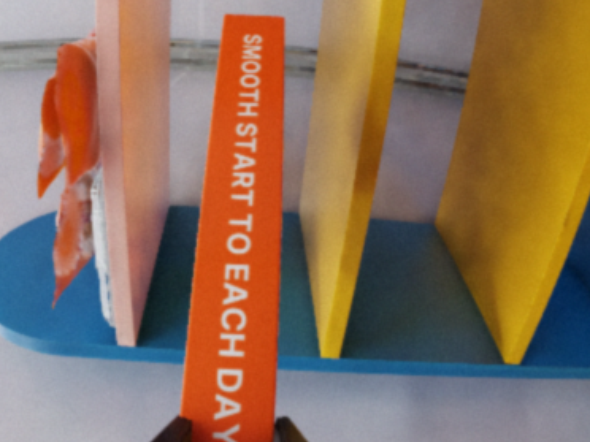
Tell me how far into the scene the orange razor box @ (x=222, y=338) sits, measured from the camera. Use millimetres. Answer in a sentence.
Measured from the camera, the orange razor box @ (x=222, y=338) is 140 millimetres away.
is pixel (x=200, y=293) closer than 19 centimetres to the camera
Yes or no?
Yes.
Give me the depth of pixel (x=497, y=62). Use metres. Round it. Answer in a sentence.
The depth of pixel (x=497, y=62) is 0.41 metres.
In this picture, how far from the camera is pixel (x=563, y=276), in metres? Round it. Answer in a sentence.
The distance from the camera to pixel (x=563, y=276) is 0.49 metres.
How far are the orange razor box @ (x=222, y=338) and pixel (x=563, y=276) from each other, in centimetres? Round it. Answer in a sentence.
The direct distance between the orange razor box @ (x=222, y=338) and pixel (x=563, y=276) works out to 44 centimetres.
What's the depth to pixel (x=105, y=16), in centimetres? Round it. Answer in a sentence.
Pixel (x=105, y=16) lies at roughly 24 centimetres from the camera.
